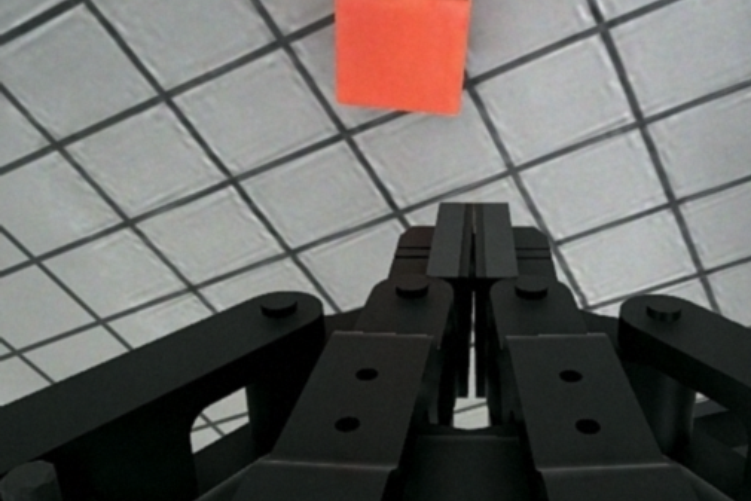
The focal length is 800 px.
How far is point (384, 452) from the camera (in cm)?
7.4
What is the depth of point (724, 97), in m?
0.261
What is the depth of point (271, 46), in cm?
25.3
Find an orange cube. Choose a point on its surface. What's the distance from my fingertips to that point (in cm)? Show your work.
Where the fingertips would meet: pixel (473, 261), depth: about 15.5 cm
Orange cube: pixel (385, 52), depth: about 21.5 cm
Forward = object depth - fingertip depth = 21.5 - 15.5 = 6.0 cm
Right of the fingertips: about -2.4 cm
Down from the fingertips: about -5.3 cm
Straight-line distance = sqrt(forward^2 + right^2 + down^2) = sqrt(6.0^2 + (-2.4)^2 + (-5.3)^2) = 8.4 cm
